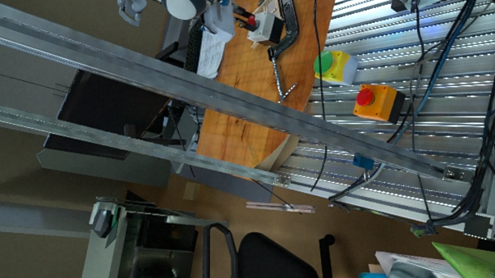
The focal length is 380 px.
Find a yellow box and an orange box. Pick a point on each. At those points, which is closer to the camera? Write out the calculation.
Yellow box: pixel (340, 65), depth ≈ 94.3 cm
Orange box: pixel (386, 107), depth ≈ 81.6 cm
Comparison: 81.6 < 94.3
Answer: orange box
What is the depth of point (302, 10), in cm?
120.3
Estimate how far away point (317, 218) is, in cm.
196.9
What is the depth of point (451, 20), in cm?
79.9
